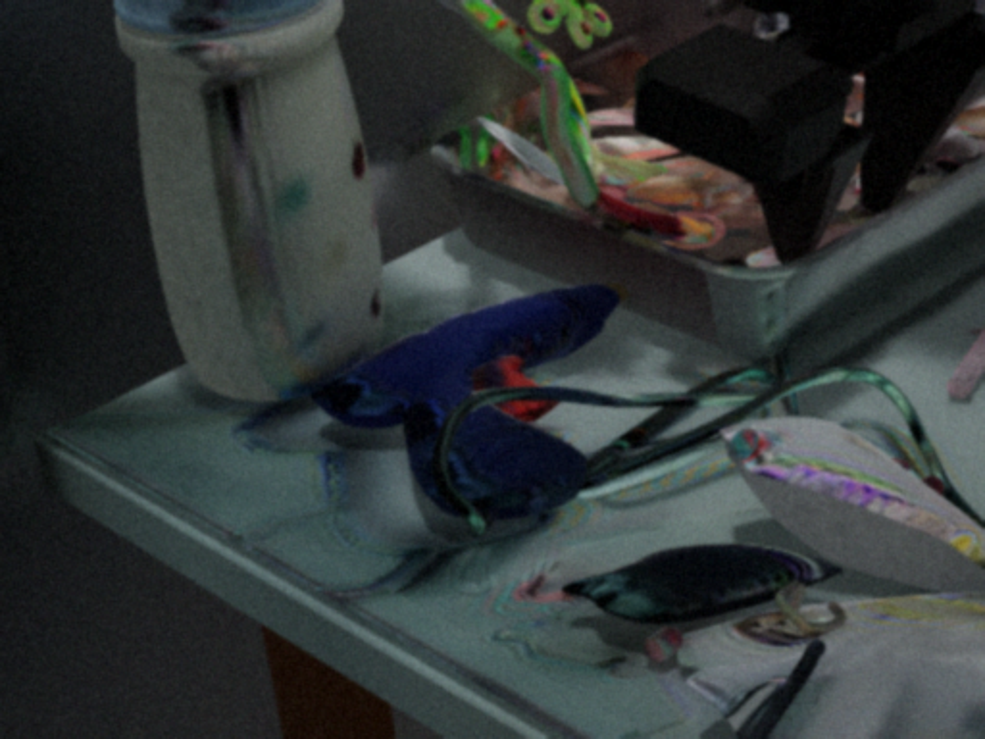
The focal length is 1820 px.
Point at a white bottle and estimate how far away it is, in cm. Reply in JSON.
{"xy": [297, 310], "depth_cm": 64.2}
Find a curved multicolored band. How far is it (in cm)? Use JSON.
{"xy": [491, 20], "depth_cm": 62.0}
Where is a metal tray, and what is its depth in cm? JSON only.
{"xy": [910, 239], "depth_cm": 68.7}
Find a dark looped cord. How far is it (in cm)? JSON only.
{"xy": [441, 451], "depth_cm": 55.1}
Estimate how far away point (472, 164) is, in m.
0.761
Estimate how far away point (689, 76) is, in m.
0.588
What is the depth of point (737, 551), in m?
0.536
